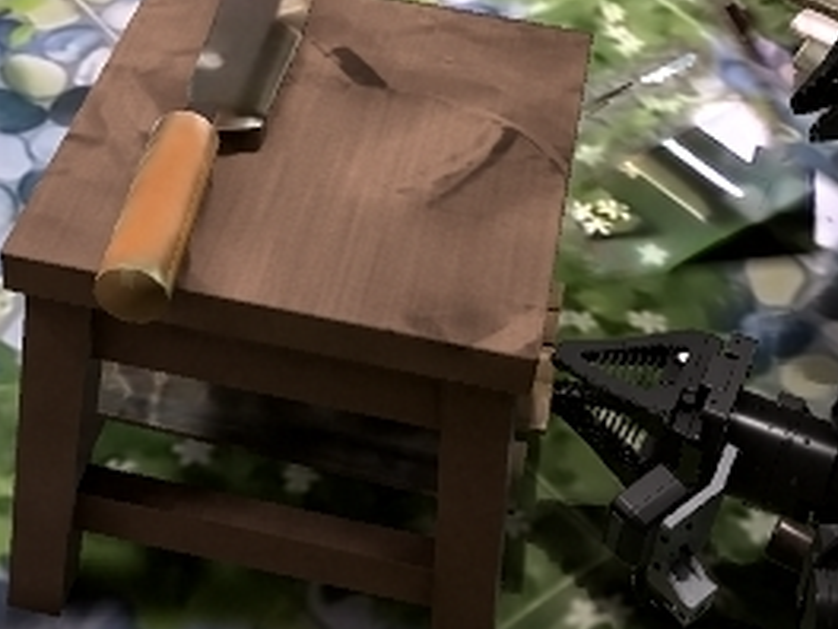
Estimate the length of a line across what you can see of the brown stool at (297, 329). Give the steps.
Actual span ≈ 23.9 cm
Opposite edges: (3, 281), (535, 369)
Span in pixels = √((535 − 3)² + (369 − 281)²) = 539 px
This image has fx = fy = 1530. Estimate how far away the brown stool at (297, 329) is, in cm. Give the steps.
Depth = focal length × actual span / span in pixels = 1530 × 23.9 / 539 = 67.8 cm
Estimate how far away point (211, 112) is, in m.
0.735
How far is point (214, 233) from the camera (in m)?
0.692
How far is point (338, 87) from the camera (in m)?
0.779
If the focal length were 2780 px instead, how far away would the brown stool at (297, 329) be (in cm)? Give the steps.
Depth = focal length × actual span / span in pixels = 2780 × 23.9 / 539 = 123.3 cm
